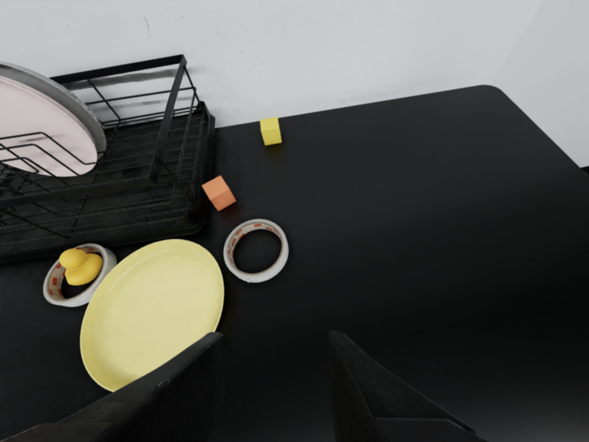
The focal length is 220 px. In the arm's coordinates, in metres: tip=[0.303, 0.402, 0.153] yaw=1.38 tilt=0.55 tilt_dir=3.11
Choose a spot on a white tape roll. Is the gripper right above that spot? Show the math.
White tape roll: pixel (276, 269)
Going straight down, the gripper lands at: (304, 348)
Offset right in the picture: about -0.035 m
Offset up in the picture: about 0.092 m
Picture right, in the arm's axes = (cos(yaw), sin(yaw)) = (cos(1.38), sin(1.38)) = (0.190, 0.982)
Picture up, in the arm's axes = (-sin(yaw), cos(yaw)) = (-0.982, 0.190)
Move = offset right * picture right + offset up * picture up = -0.035 * (0.190, 0.982) + 0.092 * (-0.982, 0.190) = (-0.097, -0.017) m
New position = tip + move = (0.303, 0.402) + (-0.097, -0.017) = (0.206, 0.385) m
Length of the move = sqrt((-0.097)^2 + (-0.017)^2) = 0.098 m
Lined up (within 0.02 m)? 0.098 >= 0.02, so no
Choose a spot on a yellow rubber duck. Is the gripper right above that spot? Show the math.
Yellow rubber duck: pixel (85, 269)
Going straight down, the gripper lands at: (304, 348)
Offset right in the picture: about -0.313 m
Offset up in the picture: about 0.100 m
Picture right, in the arm's axes = (cos(yaw), sin(yaw)) = (cos(1.38), sin(1.38)) = (0.190, 0.982)
Picture up, in the arm's axes = (-sin(yaw), cos(yaw)) = (-0.982, 0.190)
Move = offset right * picture right + offset up * picture up = -0.313 * (0.190, 0.982) + 0.100 * (-0.982, 0.190) = (-0.158, -0.288) m
New position = tip + move = (0.303, 0.402) + (-0.158, -0.288) = (0.145, 0.114) m
Length of the move = sqrt((-0.158)^2 + (-0.288)^2) = 0.328 m
Lined up (within 0.02 m)? 0.328 >= 0.02, so no
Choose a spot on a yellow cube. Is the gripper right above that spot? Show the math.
Yellow cube: pixel (272, 132)
Going straight down, the gripper lands at: (304, 348)
Offset right in the picture: about -0.051 m
Offset up in the picture: about 0.352 m
Picture right, in the arm's axes = (cos(yaw), sin(yaw)) = (cos(1.38), sin(1.38)) = (0.190, 0.982)
Picture up, in the arm's axes = (-sin(yaw), cos(yaw)) = (-0.982, 0.190)
Move = offset right * picture right + offset up * picture up = -0.051 * (0.190, 0.982) + 0.352 * (-0.982, 0.190) = (-0.355, 0.017) m
New position = tip + move = (0.303, 0.402) + (-0.355, 0.017) = (-0.052, 0.419) m
Length of the move = sqrt((-0.355)^2 + 0.017^2) = 0.355 m
Lined up (within 0.02 m)? 0.355 >= 0.02, so no
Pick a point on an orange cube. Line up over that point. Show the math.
Orange cube: pixel (217, 185)
Going straight down, the gripper lands at: (304, 348)
Offset right in the picture: about -0.133 m
Offset up in the picture: about 0.228 m
Picture right, in the arm's axes = (cos(yaw), sin(yaw)) = (cos(1.38), sin(1.38)) = (0.190, 0.982)
Picture up, in the arm's axes = (-sin(yaw), cos(yaw)) = (-0.982, 0.190)
Move = offset right * picture right + offset up * picture up = -0.133 * (0.190, 0.982) + 0.228 * (-0.982, 0.190) = (-0.249, -0.087) m
New position = tip + move = (0.303, 0.402) + (-0.249, -0.087) = (0.054, 0.315) m
Length of the move = sqrt((-0.249)^2 + (-0.087)^2) = 0.264 m
Lined up before moving (within 0.02 m)? 0.264 >= 0.02, so no
